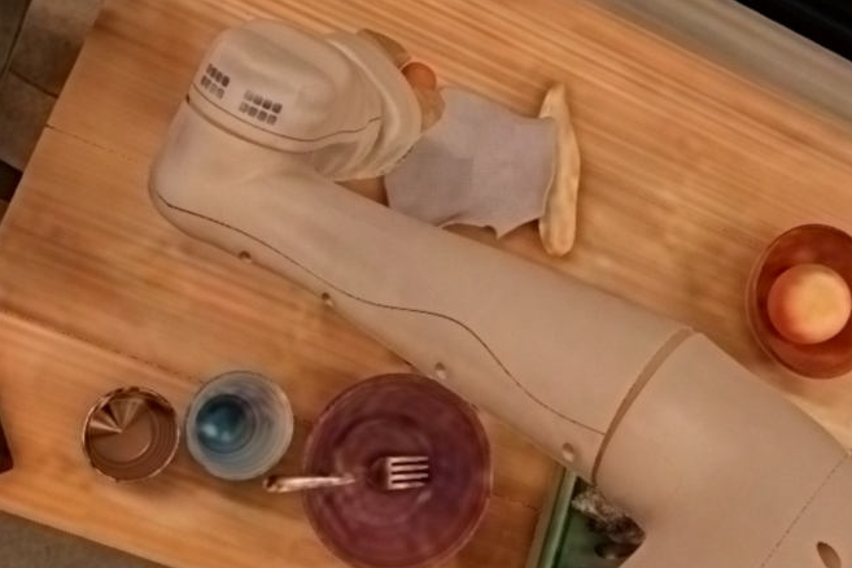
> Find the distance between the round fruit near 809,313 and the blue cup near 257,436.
49.8 cm.
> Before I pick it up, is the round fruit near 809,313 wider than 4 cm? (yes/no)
Yes.
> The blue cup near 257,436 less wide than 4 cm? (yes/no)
No.
